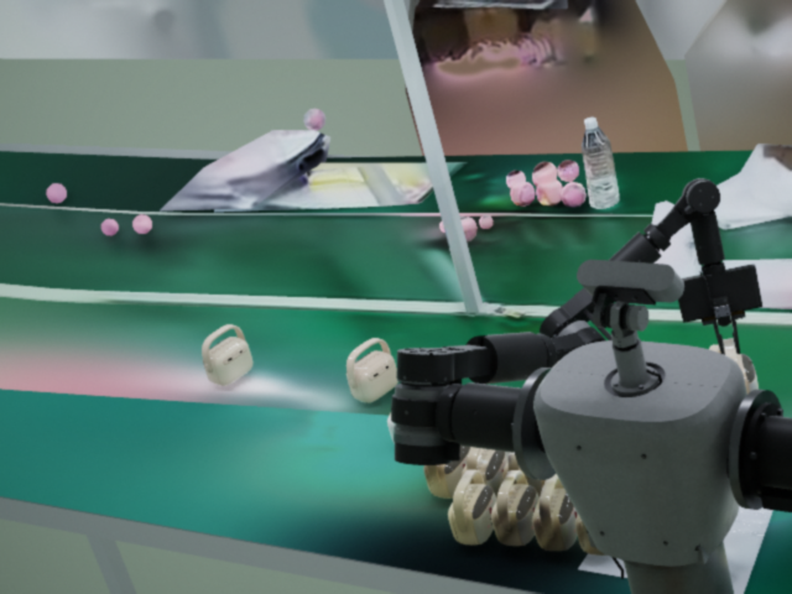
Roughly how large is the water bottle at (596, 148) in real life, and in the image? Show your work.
Actual size ≈ 22.6 cm
Endpoints: (592, 117), (605, 207)
Size in the image = √((605 - 592)² + (207 - 117)²) = 91 px
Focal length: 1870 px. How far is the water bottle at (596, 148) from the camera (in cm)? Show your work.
Depth = focal length · actual size / size in the image = 1870 · 22.6 / 91 = 464.4 cm
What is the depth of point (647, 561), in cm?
282.9
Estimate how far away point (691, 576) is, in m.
2.868
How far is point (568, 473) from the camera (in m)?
2.812
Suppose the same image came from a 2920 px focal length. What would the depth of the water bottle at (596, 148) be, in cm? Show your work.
Depth = focal length · actual size / size in the image = 2920 · 22.6 / 91 = 725.2 cm
